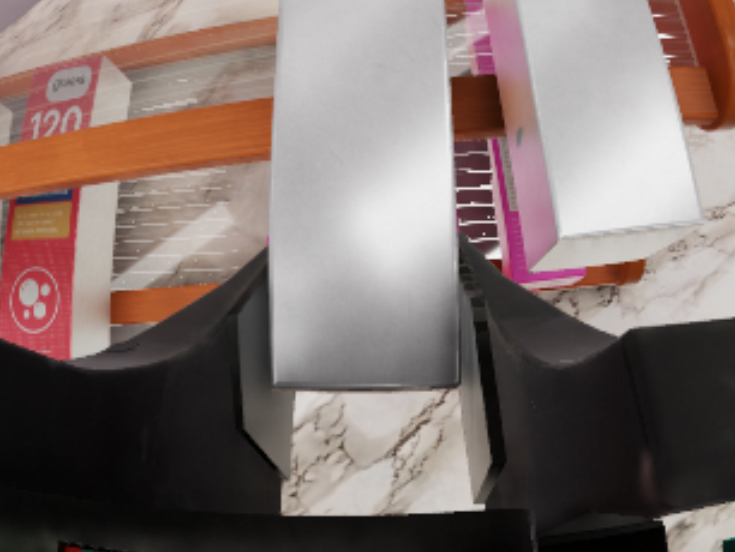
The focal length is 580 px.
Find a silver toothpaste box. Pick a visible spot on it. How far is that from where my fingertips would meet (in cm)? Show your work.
Where the fingertips would meet: pixel (371, 227), depth ≈ 14.5 cm
Silver toothpaste box: pixel (368, 171), depth ≈ 11.5 cm
Ahead = object depth - fingertip depth = 11.5 - 14.5 = -3.0 cm
Right of the fingertips ≈ 0.1 cm
Down from the fingertips ≈ -1.1 cm
Total distance = √(ahead² + right² + down²) = √((-3.0)² + 0.1² + (-1.1)²) = 3.2 cm
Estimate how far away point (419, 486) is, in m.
0.309
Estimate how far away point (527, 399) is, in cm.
6.9
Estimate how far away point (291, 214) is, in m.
0.114
